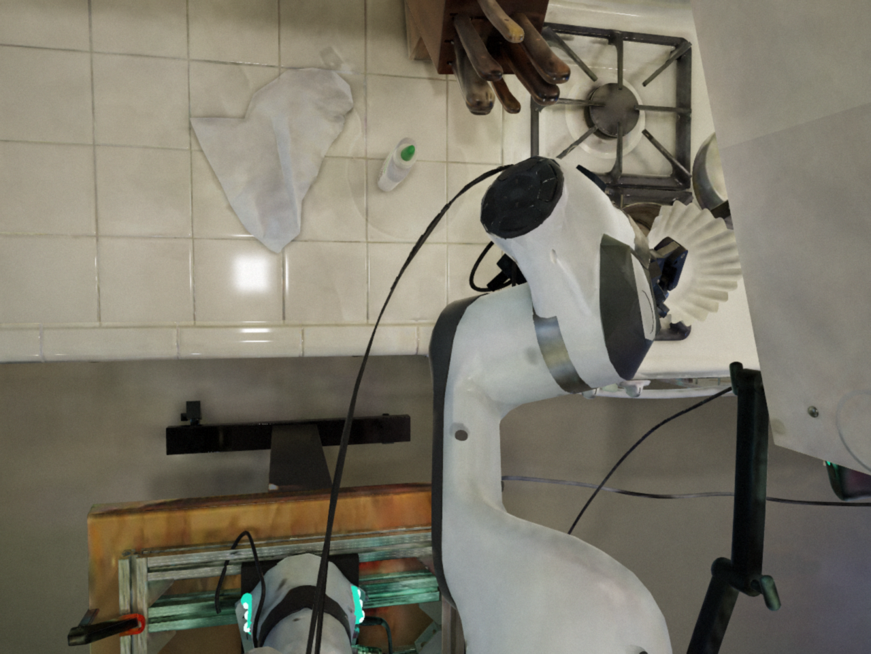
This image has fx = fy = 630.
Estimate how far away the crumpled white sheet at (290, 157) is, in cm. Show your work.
Real size ≈ 16.6 cm
Edge pixels: (224, 190), (339, 133)
Apparent size = √((339 - 224)² + (190 - 133)²) = 128 px
Distance = focal length × real size / apparent size = 630 × 16.6 / 128 = 81.7 cm
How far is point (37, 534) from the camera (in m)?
1.608
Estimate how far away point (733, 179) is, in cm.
44.6
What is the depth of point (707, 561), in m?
2.082
